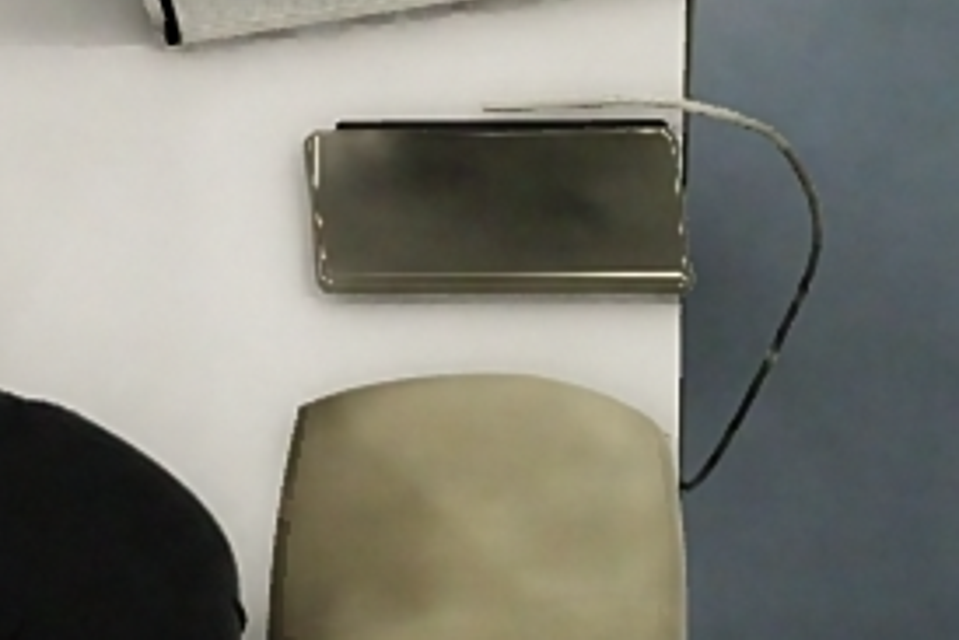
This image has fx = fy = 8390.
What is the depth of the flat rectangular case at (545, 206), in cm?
323.9
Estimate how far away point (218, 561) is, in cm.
308.2
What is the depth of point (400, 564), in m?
3.102
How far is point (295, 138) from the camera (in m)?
3.252
